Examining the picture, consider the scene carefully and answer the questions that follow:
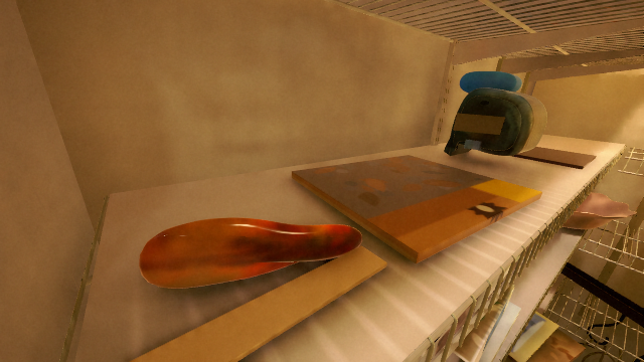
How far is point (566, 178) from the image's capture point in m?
0.41

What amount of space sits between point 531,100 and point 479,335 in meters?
0.41

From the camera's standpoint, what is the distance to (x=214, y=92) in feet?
0.99

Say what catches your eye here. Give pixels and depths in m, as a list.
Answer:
- orange-brown book (444, 206): 0.252 m
- glossy orange-red ornament (198, 239): 0.123 m
- long tan board (223, 339): 0.114 m
- brown booklet (561, 159): 0.527 m

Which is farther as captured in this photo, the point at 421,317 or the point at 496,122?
the point at 496,122

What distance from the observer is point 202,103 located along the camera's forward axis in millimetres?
297

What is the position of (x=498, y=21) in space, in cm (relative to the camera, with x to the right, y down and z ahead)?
(31.6, -28.5, 42.1)

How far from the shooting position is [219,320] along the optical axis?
0.12 meters

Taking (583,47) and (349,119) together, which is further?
(583,47)

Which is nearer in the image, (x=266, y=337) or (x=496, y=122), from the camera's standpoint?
(x=266, y=337)

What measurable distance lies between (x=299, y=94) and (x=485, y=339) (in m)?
0.44

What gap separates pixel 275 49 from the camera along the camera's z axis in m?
0.33

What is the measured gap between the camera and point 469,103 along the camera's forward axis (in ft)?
1.52

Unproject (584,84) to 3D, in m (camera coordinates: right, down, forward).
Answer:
(1.038, -0.380, 0.932)

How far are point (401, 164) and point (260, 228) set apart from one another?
0.32 m

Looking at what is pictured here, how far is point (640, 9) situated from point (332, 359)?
621 mm

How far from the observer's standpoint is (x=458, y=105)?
27.09 inches

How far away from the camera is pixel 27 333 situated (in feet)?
0.39
